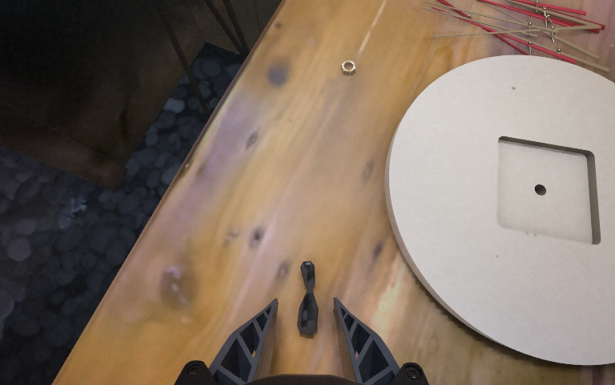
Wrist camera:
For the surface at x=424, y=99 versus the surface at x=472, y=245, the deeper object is the surface at x=424, y=99.
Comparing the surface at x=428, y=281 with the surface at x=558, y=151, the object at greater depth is the surface at x=558, y=151.
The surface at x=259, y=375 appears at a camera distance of 11.0 centimetres.
